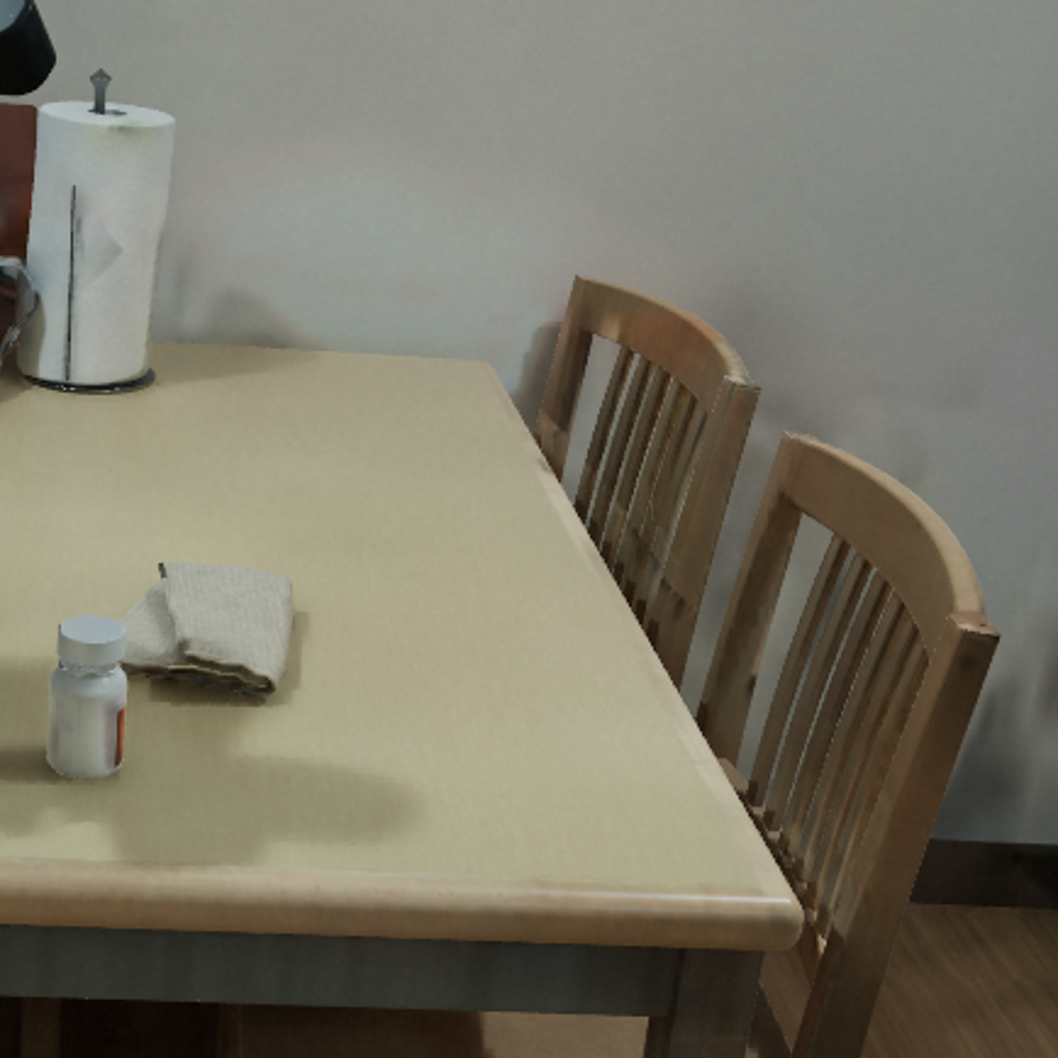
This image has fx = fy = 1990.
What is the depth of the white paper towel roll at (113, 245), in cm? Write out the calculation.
Physical size ≈ 13.9 cm
Edges: (29, 237), (160, 250)
Size in pixels = √((160 - 29)² + (250 - 237)²) = 132 px
Distance = focal length × physical size / size in pixels = 1990 × 13.9 / 132 = 209.6 cm
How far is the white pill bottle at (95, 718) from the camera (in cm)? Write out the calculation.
Physical size ≈ 4.9 cm
Edges: (48, 717), (123, 719)
Size in pixels = √((123 - 48)² + (719 - 717)²) = 75 px
Distance = focal length × physical size / size in pixels = 1990 × 4.9 / 75 = 130.0 cm
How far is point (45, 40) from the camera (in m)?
0.785
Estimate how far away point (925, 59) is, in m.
2.385
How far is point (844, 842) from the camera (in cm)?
160.1
